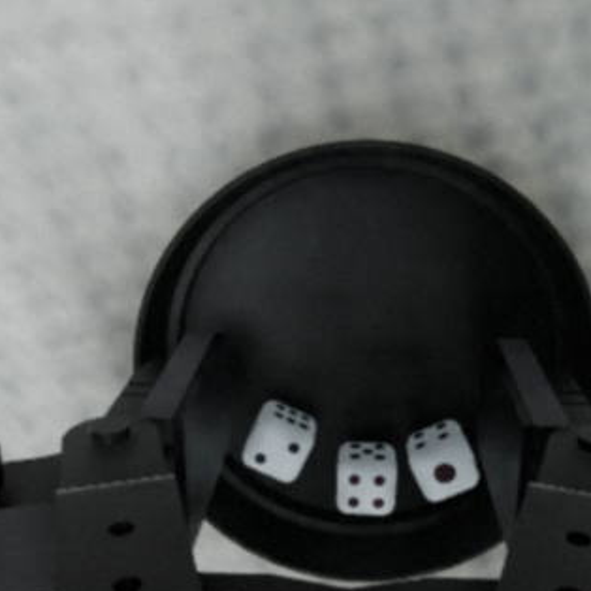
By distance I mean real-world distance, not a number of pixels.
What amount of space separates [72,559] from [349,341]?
94 millimetres

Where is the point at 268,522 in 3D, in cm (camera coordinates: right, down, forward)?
(-0.5, 4.5, 17.0)

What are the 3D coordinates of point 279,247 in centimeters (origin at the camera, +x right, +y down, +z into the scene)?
(-0.3, -0.9, 16.3)

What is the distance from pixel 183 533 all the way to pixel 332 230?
8.8 cm

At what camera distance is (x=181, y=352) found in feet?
0.466

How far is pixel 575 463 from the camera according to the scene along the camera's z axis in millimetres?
103

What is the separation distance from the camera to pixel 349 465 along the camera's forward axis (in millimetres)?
162

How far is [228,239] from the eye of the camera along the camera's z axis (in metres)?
0.163

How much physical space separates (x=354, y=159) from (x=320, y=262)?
0.069 ft

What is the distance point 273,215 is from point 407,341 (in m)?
0.035

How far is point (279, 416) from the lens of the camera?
16.2cm

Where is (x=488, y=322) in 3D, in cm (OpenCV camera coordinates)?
(3.7, 0.5, 16.3)

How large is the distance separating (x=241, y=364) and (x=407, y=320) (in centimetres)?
3.3

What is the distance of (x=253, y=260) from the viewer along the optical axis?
0.164 metres

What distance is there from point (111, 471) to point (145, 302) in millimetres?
52

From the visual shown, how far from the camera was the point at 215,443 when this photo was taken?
14.4 cm

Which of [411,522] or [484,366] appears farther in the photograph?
[411,522]

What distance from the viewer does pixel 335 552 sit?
6.62 inches

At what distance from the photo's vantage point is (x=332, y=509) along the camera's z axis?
176 millimetres
